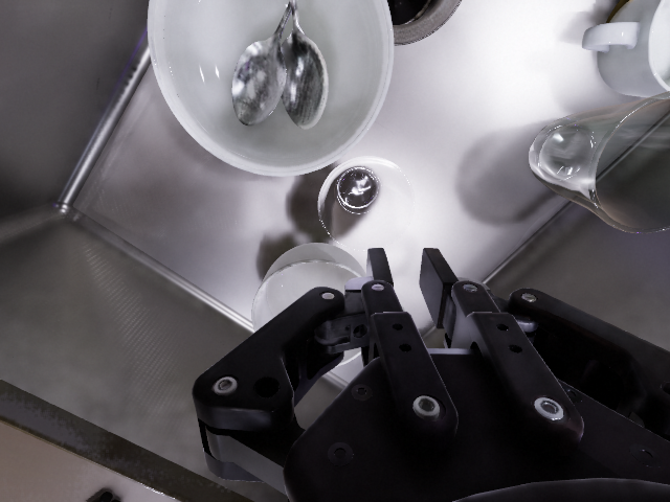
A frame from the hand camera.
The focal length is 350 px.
Query: Please identify which of the small glass located at column 360, row 189 and the surface at column 327, row 481 is nearest the camera.
A: the small glass located at column 360, row 189
B: the surface at column 327, row 481
Result: B
Query: what is distance of the clear glass located at column 589, row 165 to the camera
A: 40.7 cm
B: 21.7 cm
C: 76.2 cm
D: 11.6 cm
Result: B
Query: distance from camera to the surface at column 330, row 479?
A: 67.9 cm
B: 14.1 cm
C: 6.4 cm
D: 30.9 cm
Result: C
